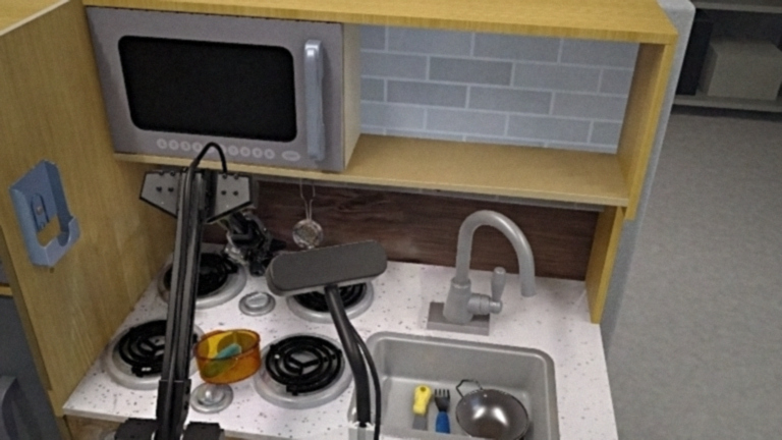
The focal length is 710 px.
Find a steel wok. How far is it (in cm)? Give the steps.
Position in the image: (497, 407)
Edges: (456, 408), (527, 411)
Size in pixels = √((527 − 456)² + (411 − 408)²) = 71 px
True size ≈ 9.4 cm
Depth = focal length × true size / size in pixels = 710 × 9.4 / 71 = 94.0 cm
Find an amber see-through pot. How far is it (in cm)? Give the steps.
Position in the image: (231, 366)
Edges: (195, 358), (260, 355)
Size in pixels = √((260 − 195)² + (358 − 355)²) = 65 px
True size ≈ 8.1 cm
Depth = focal length × true size / size in pixels = 710 × 8.1 / 65 = 88.5 cm
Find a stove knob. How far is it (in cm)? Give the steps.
Position in the image: (210, 399)
Edges: (195, 394), (225, 394)
Size in pixels = 225 − 195 = 30 px
True size ≈ 3.8 cm
Depth = focal length × true size / size in pixels = 710 × 3.8 / 30 = 89.9 cm
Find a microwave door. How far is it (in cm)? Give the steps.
Position in the image: (255, 111)
Edges: (100, 80), (343, 97)
Size in pixels = √((343 − 100)² + (97 − 80)²) = 244 px
True size ≈ 31.0 cm
Depth = focal length × true size / size in pixels = 710 × 31.0 / 244 = 90.2 cm
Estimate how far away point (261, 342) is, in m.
1.001
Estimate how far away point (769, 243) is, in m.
2.359
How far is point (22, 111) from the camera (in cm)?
75.8
